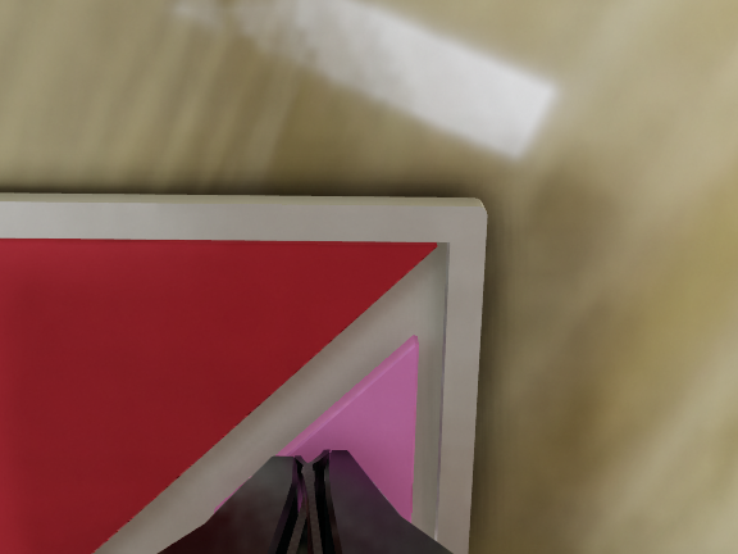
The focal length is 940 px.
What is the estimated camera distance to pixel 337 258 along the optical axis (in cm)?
11.9

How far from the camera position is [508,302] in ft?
0.423

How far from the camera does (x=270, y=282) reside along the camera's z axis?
120mm

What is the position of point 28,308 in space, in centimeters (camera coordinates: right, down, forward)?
(-4.4, 0.4, 12.0)

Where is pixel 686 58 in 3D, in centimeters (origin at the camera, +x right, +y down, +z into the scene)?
(3.9, -2.7, 11.8)

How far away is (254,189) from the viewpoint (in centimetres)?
12.2

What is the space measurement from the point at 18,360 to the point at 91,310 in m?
0.013

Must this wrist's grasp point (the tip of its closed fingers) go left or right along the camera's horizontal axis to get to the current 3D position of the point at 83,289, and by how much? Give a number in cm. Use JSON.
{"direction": "left", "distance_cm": 2.9}

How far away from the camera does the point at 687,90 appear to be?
0.119 meters

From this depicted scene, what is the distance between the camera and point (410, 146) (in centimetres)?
12.1

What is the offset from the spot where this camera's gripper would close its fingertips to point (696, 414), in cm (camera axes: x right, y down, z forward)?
(5.4, -1.2, 0.4)

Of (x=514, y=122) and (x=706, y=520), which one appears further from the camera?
(x=706, y=520)

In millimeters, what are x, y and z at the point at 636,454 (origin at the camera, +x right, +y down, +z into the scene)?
(39, 26, 138)

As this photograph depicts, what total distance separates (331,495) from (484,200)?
0.144 feet

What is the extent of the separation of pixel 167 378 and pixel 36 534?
32mm

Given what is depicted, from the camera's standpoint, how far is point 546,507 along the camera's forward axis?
0.463 ft

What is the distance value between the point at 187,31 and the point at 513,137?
43 millimetres

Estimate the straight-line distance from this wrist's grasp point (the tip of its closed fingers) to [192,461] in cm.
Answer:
1.9

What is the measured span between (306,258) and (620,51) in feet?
0.153

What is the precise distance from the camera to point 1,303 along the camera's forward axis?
0.120 m

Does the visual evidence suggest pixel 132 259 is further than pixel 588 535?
No

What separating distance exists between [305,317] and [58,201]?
1.35 inches

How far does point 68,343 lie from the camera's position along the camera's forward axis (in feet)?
0.401
